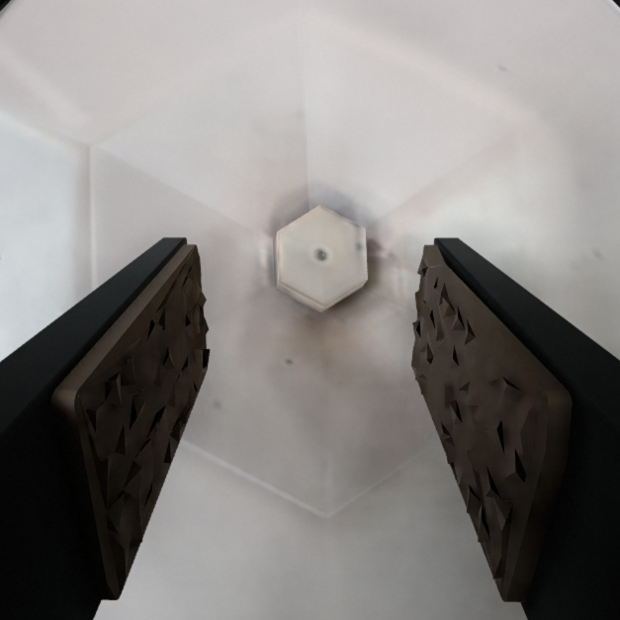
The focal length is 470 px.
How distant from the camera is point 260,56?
0.369 ft

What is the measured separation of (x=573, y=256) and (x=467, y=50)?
0.058 m

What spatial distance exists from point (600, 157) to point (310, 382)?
3.69 inches

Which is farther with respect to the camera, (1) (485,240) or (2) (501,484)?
(1) (485,240)

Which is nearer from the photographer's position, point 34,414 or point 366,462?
point 34,414

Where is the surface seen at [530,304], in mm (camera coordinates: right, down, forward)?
(25, -1, 54)

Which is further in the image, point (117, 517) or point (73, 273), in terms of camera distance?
point (73, 273)

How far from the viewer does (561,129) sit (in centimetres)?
11.6

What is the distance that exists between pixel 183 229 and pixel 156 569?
8.3 cm

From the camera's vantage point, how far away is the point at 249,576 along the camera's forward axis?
116 millimetres

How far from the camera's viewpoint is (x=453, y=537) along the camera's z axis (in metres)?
0.116

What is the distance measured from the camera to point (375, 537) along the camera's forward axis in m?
0.113

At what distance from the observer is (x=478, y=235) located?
11.4 cm

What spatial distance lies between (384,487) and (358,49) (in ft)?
0.345

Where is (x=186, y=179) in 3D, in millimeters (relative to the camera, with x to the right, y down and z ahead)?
(-31, -33, 115)

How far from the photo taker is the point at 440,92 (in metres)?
0.112

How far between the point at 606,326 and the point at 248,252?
0.299 ft

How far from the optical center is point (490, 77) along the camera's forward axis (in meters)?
0.115

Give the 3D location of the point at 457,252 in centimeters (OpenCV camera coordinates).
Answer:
(2.3, -0.9, 7.2)

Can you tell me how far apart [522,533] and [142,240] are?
99 mm

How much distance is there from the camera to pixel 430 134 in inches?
4.51
